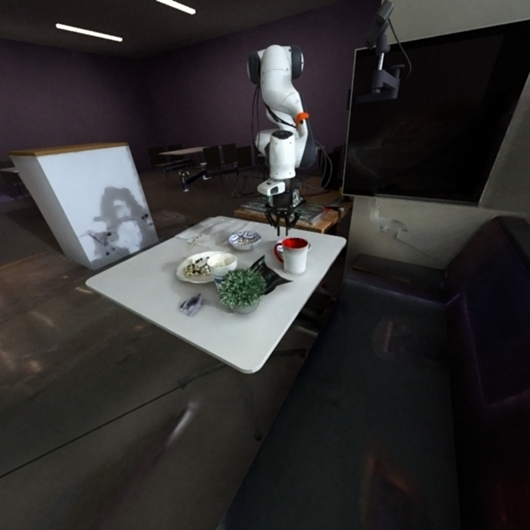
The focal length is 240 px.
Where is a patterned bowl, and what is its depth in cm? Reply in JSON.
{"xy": [255, 237], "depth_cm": 107.0}
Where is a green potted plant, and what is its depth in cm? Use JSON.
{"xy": [246, 298], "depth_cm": 62.2}
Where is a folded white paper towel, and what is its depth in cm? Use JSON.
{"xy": [221, 228], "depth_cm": 122.4}
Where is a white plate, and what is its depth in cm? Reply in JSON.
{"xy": [203, 254], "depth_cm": 96.5}
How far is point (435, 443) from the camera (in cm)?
58.6
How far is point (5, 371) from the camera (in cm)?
143.0
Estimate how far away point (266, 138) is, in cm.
118.1
